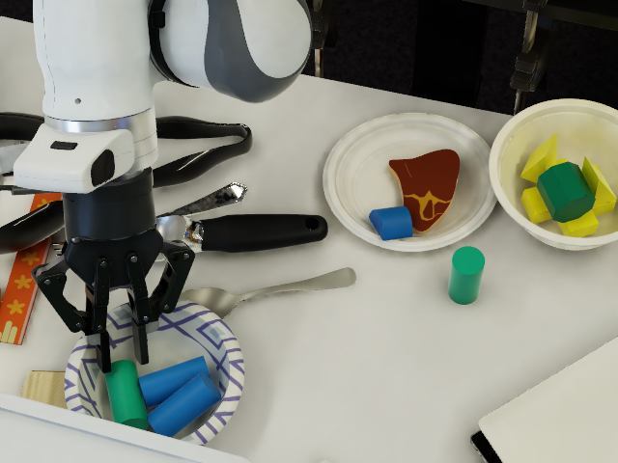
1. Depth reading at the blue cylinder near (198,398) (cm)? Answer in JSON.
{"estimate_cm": 107.4}
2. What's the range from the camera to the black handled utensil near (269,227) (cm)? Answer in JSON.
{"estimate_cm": 117.6}
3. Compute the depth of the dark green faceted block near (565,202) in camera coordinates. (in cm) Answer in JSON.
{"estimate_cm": 114.1}
